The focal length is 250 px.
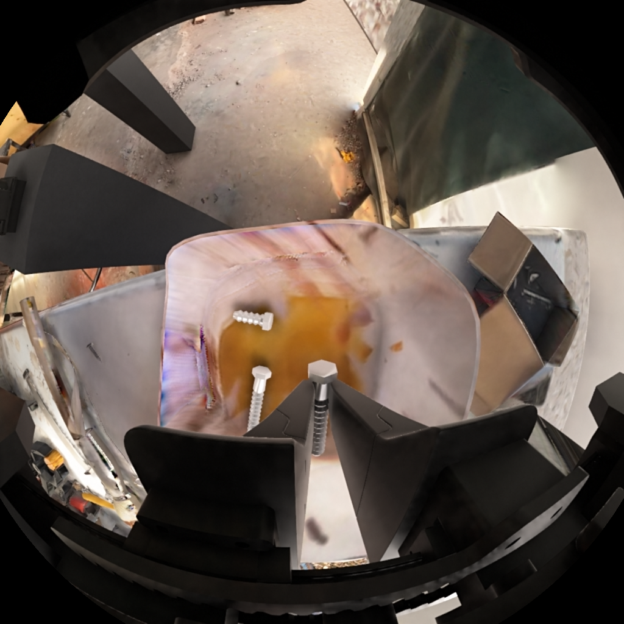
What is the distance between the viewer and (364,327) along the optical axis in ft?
0.499

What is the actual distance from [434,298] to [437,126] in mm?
669

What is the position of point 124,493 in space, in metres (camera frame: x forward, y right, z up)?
(0.156, -0.191, -0.185)

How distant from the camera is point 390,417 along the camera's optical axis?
0.203 feet

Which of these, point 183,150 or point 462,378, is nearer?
point 462,378

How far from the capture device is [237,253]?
0.126 metres

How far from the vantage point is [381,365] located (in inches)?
6.04

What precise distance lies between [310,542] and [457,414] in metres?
0.124

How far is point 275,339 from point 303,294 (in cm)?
3.2

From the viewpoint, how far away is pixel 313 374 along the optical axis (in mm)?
91

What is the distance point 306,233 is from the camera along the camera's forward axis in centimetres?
11.4

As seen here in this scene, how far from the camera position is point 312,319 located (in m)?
0.150

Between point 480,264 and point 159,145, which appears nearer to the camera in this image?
point 480,264

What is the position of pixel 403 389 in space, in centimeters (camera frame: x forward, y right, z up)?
(12.8, 5.1, -4.3)

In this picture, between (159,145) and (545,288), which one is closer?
(545,288)

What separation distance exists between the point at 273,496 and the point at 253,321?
0.373 ft

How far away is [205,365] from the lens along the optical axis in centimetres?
15.2
